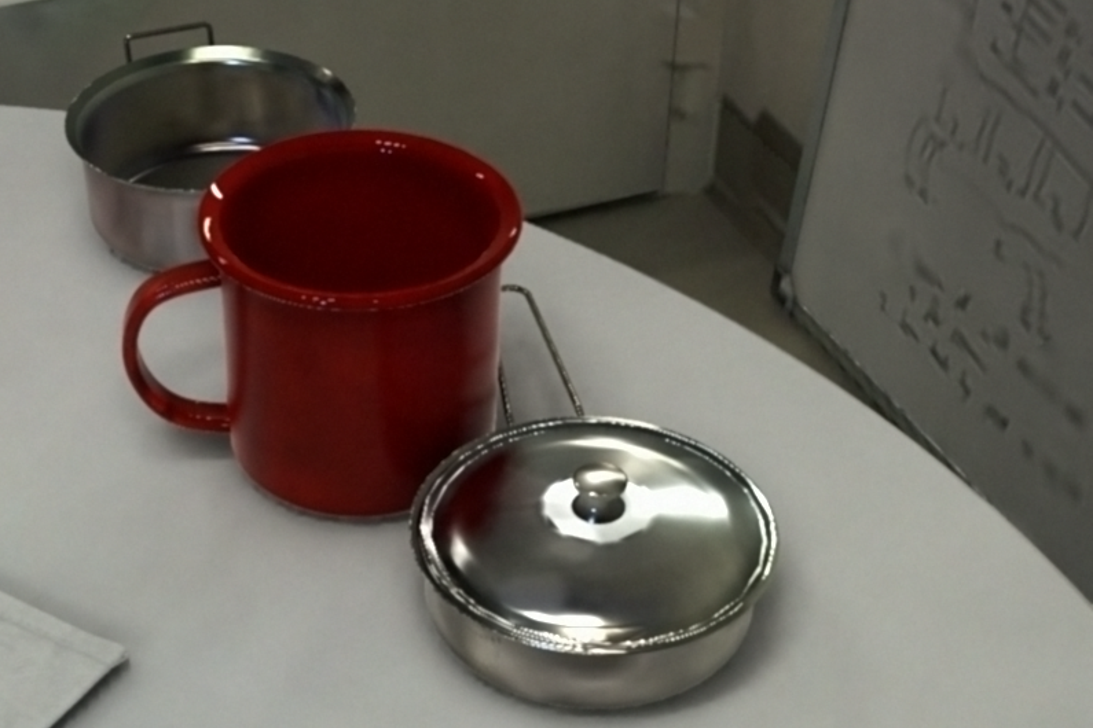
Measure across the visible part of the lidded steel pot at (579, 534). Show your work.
Real size ~ 9.6 cm
Opposite edges: (418, 517), (778, 555)
Size in the image = sqrt((778 - 418)**2 + (555 - 517)**2) = 362 px
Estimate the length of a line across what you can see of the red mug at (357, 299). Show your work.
Real size ~ 11.2 cm
Opposite edges: (240, 466), (463, 149)
Size in the image = sqrt((463 - 240)**2 + (466 - 149)**2) = 388 px
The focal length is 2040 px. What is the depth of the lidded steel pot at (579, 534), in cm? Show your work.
Distance = focal length * real size / size in the image = 2040 * 9.6 / 362 = 54.1 cm
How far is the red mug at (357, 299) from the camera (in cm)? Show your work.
Distance = focal length * real size / size in the image = 2040 * 11.2 / 388 = 58.9 cm
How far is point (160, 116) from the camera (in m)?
0.736
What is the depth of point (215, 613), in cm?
56.5
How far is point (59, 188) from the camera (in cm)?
73.4
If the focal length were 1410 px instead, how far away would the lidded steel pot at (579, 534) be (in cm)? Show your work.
Distance = focal length * real size / size in the image = 1410 * 9.6 / 362 = 37.4 cm
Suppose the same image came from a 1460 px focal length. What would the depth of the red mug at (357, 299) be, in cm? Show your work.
Distance = focal length * real size / size in the image = 1460 * 11.2 / 388 = 42.1 cm
